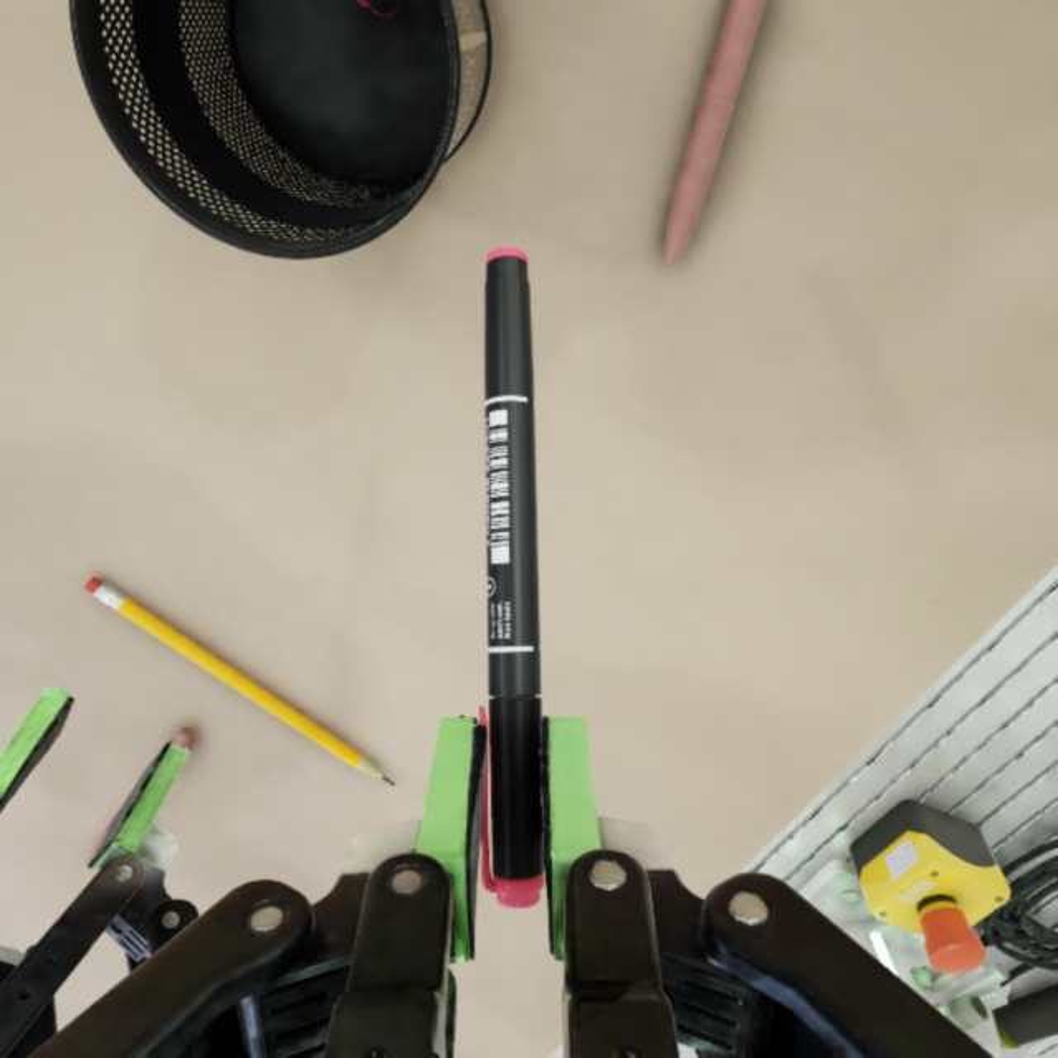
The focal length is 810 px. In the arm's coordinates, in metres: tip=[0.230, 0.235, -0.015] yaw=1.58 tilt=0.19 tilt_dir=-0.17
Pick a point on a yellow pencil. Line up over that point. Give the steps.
Yellow pencil: pixel (265, 701)
Where the gripper would land: (516, 737)
Offset right in the image ≈ -0.132 m
Offset up in the image ≈ -0.161 m (as if seen from straight overhead; perspective puts the point's pixel above the landing spot)
Image right, in the arm's axes = (cos(yaw), sin(yaw)) = (cos(1.58), sin(1.58)) = (-0.009, 1.000)
Image up, in the arm's axes = (-sin(yaw), cos(yaw)) = (-1.000, -0.009)
Move = offset right * image right + offset up * image up = -0.132 * (-0.009, 1.000) + (-0.161) * (-1.000, -0.009) = (0.162, -0.131) m
New position = tip + move = (0.230, 0.235) + (0.162, -0.131) = (0.392, 0.104) m
Length of the move = sqrt(0.162^2 + (-0.131)^2) = 0.208 m
Lined up before the move (within 0.02 m)? 0.208 >= 0.02, so no
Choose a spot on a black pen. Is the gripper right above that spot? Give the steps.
Black pen: pixel (511, 339)
Where the gripper would land: (516, 737)
Offset right in the image ≈ -0.002 m
Offset up in the image ≈ 0.068 m
Image right, in the arm's axes = (cos(yaw), sin(yaw)) = (cos(1.58), sin(1.58)) = (-0.009, 1.000)
Image up, in the arm's axes = (-sin(yaw), cos(yaw)) = (-1.000, -0.009)
Move = offset right * image right + offset up * image up = -0.002 * (-0.009, 1.000) + 0.068 * (-1.000, -0.009) = (-0.068, -0.003) m
New position = tip + move = (0.230, 0.235) + (-0.068, -0.003) = (0.162, 0.232) m
Length of the move = sqrt((-0.068)^2 + (-0.003)^2) = 0.068 m
Lined up (within 0.02 m)? 0.068 >= 0.02, so no
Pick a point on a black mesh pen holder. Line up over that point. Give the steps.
Black mesh pen holder: pixel (405, 78)
Where the gripper would land: (516, 737)
Offset right in the image ≈ -0.041 m
Offset up in the image ≈ 0.107 m
Image right, in the arm's axes = (cos(yaw), sin(yaw)) = (cos(1.58), sin(1.58)) = (-0.009, 1.000)
Image up, in the arm's axes = (-sin(yaw), cos(yaw)) = (-1.000, -0.009)
Move = offset right * image right + offset up * image up = -0.041 * (-0.009, 1.000) + 0.107 * (-1.000, -0.009) = (-0.107, -0.042) m
New position = tip + move = (0.230, 0.235) + (-0.107, -0.042) = (0.123, 0.193) m
Length of the move = sqrt((-0.107)^2 + (-0.042)^2) = 0.115 m
Lined up before the move (within 0.02 m)? 0.115 >= 0.02, so no
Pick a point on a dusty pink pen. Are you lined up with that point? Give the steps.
Dusty pink pen: pixel (683, 222)
Where the gripper would land: (516, 737)
Offset right in the image ≈ 0.050 m
Offset up in the image ≈ 0.066 m
Image right, in the arm's axes = (cos(yaw), sin(yaw)) = (cos(1.58), sin(1.58)) = (-0.009, 1.000)
Image up, in the arm's axes = (-sin(yaw), cos(yaw)) = (-1.000, -0.009)
Move = offset right * image right + offset up * image up = 0.050 * (-0.009, 1.000) + 0.066 * (-1.000, -0.009) = (-0.066, 0.049) m
New position = tip + move = (0.230, 0.235) + (-0.066, 0.049) = (0.164, 0.284) m
Length of the move = sqrt((-0.066)^2 + 0.049^2) = 0.082 m
Lined up (within 0.02 m)? 0.082 >= 0.02, so no
